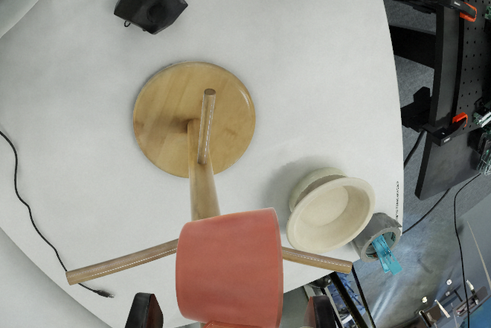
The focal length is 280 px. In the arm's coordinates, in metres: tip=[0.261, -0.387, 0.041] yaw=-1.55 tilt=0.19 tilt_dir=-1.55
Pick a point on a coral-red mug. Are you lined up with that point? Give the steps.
Coral-red mug: at (234, 256)
Going straight down, the gripper lands at: (217, 229)
Error right in the image ≈ 0.002 m
Error up in the image ≈ 0.020 m (measured parallel to the ground, though from here the point appears below the landing spot)
Image right, in the arm's axes = (cos(yaw), sin(yaw)) = (cos(-1.55), sin(-1.55)) = (0.021, -1.000)
Image up, in the arm's axes = (-sin(yaw), cos(yaw)) = (1.000, 0.021)
Move = error right × image right + error up × image up = 0.002 × (0.021, -1.000) + 0.020 × (1.000, 0.021) = (0.020, -0.002) m
Goal = tip + move = (0.261, -0.387) + (0.020, -0.002) = (0.281, -0.389) m
Distance to move = √(0.020² + (-0.002)²) = 0.02010 m
Lined up (within 0.02 m)? 0.02010 ≥ 0.02, so no
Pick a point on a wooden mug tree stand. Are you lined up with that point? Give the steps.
Wooden mug tree stand: at (207, 105)
Going straight down, the gripper lands at: (217, 229)
Error right in the image ≈ 0.003 m
Error up in the image ≈ 0.036 m
Image right, in the arm's axes = (cos(yaw), sin(yaw)) = (cos(-1.55), sin(-1.55)) = (0.021, -1.000)
Image up, in the arm's axes = (-sin(yaw), cos(yaw)) = (1.000, 0.021)
Move = error right × image right + error up × image up = 0.003 × (0.021, -1.000) + 0.036 × (1.000, 0.021) = (0.036, -0.002) m
Goal = tip + move = (0.261, -0.387) + (0.036, -0.002) = (0.297, -0.389) m
Distance to move = √(0.036² + (-0.002)²) = 0.036 m
Lined up (within 0.02 m)? 0.036 ≥ 0.02, so no
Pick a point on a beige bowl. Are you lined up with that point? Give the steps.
Beige bowl: at (342, 205)
Going straight down, the gripper lands at: (217, 229)
Error right in the image ≈ 0.229 m
Error up in the image ≈ -0.202 m (measured parallel to the ground, though from here the point appears above the landing spot)
Image right, in the arm's axes = (cos(yaw), sin(yaw)) = (cos(-1.55), sin(-1.55)) = (0.021, -1.000)
Image up, in the arm's axes = (-sin(yaw), cos(yaw)) = (1.000, 0.021)
Move = error right × image right + error up × image up = 0.229 × (0.021, -1.000) + (-0.202) × (1.000, 0.021) = (-0.197, -0.233) m
Goal = tip + move = (0.261, -0.387) + (-0.197, -0.233) = (0.064, -0.620) m
Distance to move = √((-0.197)² + (-0.233)²) = 0.305 m
Lined up (within 0.02 m)? 0.305 ≥ 0.02, so no
